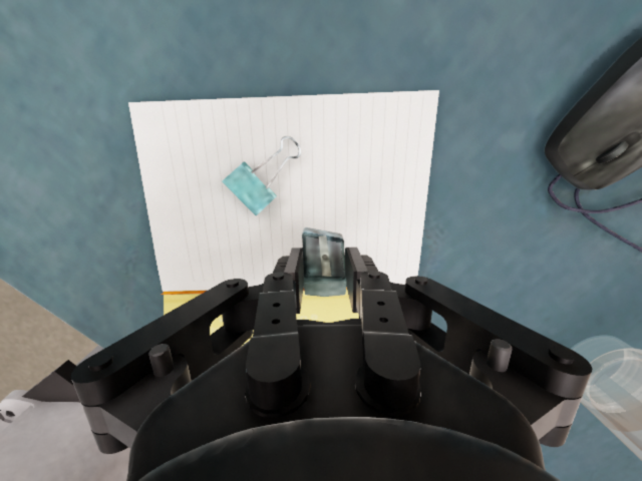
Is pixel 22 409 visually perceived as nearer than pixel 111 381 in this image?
No

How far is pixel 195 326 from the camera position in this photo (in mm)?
88

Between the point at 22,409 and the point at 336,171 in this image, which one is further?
the point at 22,409

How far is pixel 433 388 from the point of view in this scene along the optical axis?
0.062 m

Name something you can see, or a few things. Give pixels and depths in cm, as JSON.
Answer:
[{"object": "small pencil sharpener", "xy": [328, 246], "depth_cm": 14.8}, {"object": "computer mouse cord", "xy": [579, 206], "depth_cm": 20.0}, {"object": "binder clip", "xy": [252, 191], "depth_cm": 18.2}]

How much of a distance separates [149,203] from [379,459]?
0.219 metres

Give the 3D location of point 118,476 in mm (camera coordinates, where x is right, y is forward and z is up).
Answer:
(-171, 228, -200)

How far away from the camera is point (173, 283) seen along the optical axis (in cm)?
21.6

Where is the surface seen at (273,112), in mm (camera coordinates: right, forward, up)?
(-31, 176, 84)

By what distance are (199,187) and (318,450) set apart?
0.196 meters

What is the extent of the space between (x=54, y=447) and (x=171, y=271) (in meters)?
0.171

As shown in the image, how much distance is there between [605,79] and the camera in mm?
163

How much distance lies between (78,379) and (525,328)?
0.398 feet

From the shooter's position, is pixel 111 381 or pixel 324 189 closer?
pixel 111 381

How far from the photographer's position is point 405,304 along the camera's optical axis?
0.109 meters

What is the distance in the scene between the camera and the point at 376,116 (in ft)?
0.582

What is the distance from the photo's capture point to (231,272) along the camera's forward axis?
0.213 metres

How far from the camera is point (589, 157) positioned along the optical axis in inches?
6.66
